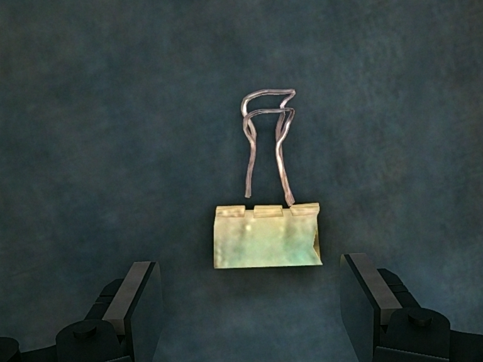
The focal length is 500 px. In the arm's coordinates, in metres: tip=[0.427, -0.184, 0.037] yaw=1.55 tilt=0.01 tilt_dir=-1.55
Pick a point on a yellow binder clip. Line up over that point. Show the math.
Yellow binder clip: at (246, 241)
Where the gripper would land: (250, 266)
Gap right in the image ≈ -0.001 m
Gap up in the image ≈ 0.011 m
Image right, in the arm's axes = (cos(yaw), sin(yaw)) = (cos(1.55), sin(1.55)) = (0.021, 1.000)
Image up, in the arm's axes = (-sin(yaw), cos(yaw)) = (-1.000, 0.021)
Move = gap right * image right + gap up * image up = -0.001 * (0.021, 1.000) + 0.011 * (-1.000, 0.021) = (-0.011, -0.001) m
Goal = tip + move = (0.427, -0.184) + (-0.011, -0.001) = (0.416, -0.185) m
Length of the move = sqrt((-0.011)^2 + (-0.001)^2) = 0.011 m
Already lined up (within 0.02 m)? 0.011 < 0.02, so yes
